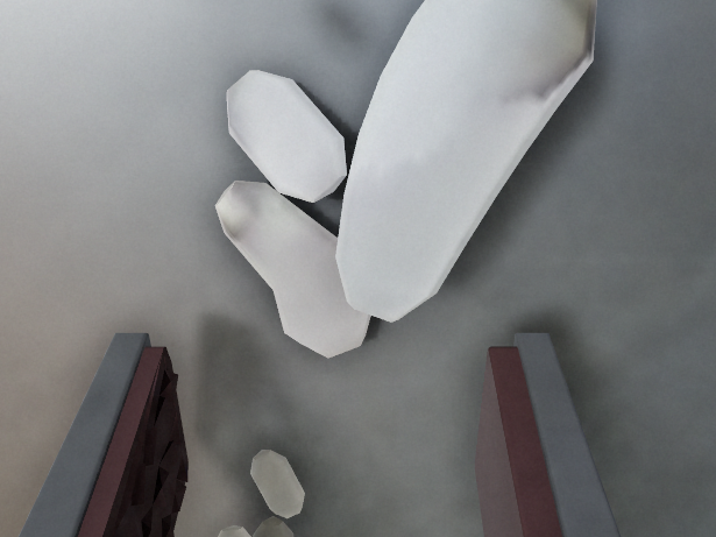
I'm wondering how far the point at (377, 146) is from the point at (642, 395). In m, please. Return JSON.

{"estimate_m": 0.060}

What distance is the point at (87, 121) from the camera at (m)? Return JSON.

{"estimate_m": 0.089}

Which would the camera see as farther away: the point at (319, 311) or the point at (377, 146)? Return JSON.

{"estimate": "point at (319, 311)"}

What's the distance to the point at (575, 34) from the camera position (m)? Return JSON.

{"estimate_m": 0.061}

